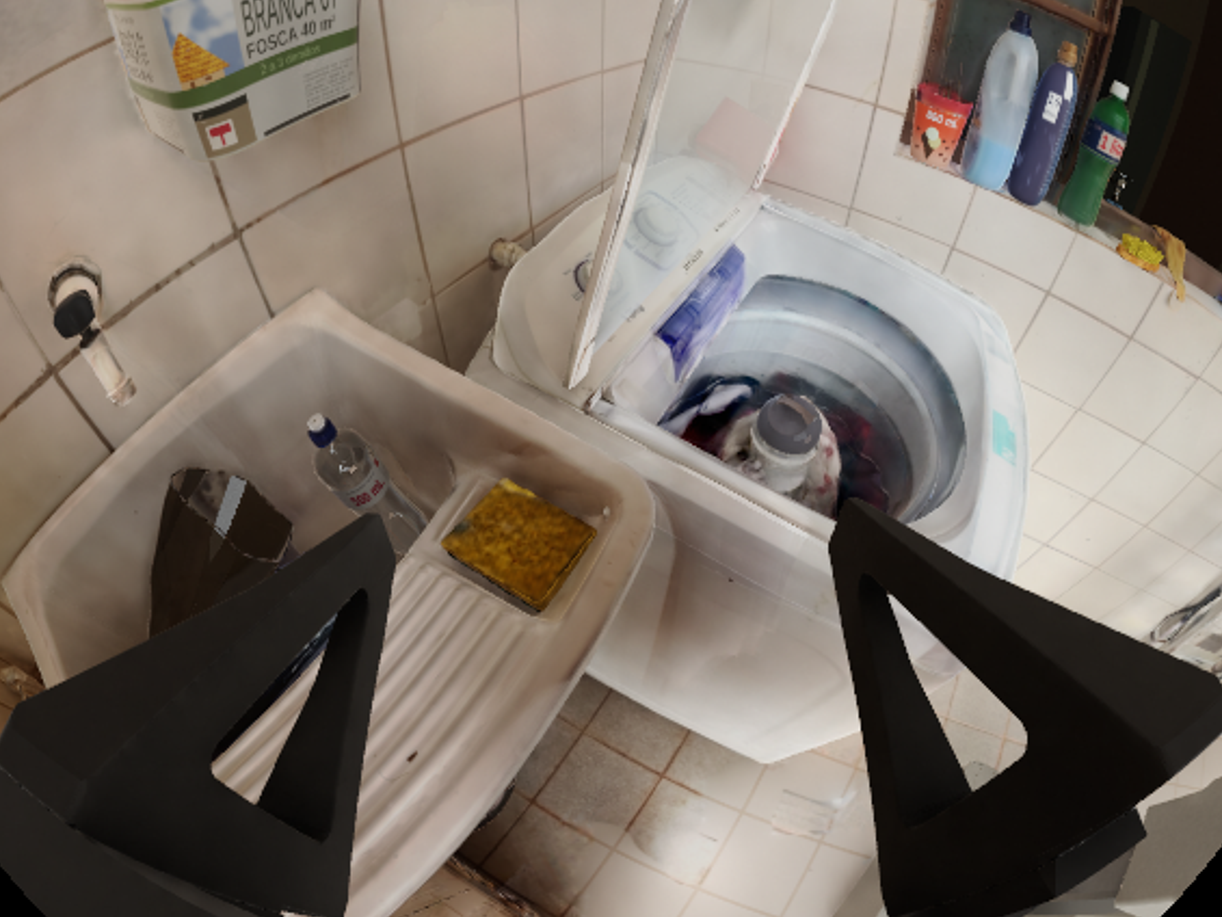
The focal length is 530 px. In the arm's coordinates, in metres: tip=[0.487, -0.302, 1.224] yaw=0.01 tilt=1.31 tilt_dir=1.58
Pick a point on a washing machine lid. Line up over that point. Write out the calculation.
Washing machine lid: pixel (749, 11)
Spot straight below the gripper: (599, 782)
Gap right in the image ≈ 0.119 m
Gap up in the image ≈ 0.423 m
Image right, in the arm's axes = (cos(yaw), sin(yaw)) = (cos(0.01), sin(0.01)) = (1.000, 0.010)
Image up, in the arm's axes = (-sin(yaw), cos(yaw)) = (-0.010, 1.000)
Move = gap right · image right + gap up · image up = 0.119 · (1.000, 0.010) + 0.423 · (-0.010, 1.000) = (0.115, 0.424) m
Goal = tip + move = (0.487, -0.302) + (0.115, 0.424) = (0.602, 0.122) m
Distance to move = √(0.115² + 0.424²) = 0.439 m
Already lined up (within 0.02 m)? 0.439 ≥ 0.02, so no
